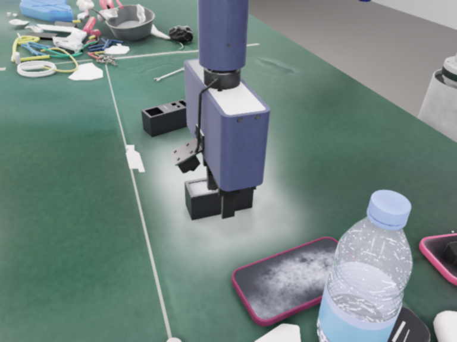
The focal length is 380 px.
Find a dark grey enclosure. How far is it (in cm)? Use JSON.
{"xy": [173, 114], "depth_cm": 74.8}
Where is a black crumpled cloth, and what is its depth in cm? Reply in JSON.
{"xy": [180, 34], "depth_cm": 123.8}
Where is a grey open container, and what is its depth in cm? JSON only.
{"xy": [131, 25], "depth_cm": 136.6}
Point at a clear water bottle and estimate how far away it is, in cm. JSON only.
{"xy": [369, 252], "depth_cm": 30.4}
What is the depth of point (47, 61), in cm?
107.3
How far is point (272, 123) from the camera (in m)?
0.81
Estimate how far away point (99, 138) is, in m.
0.74
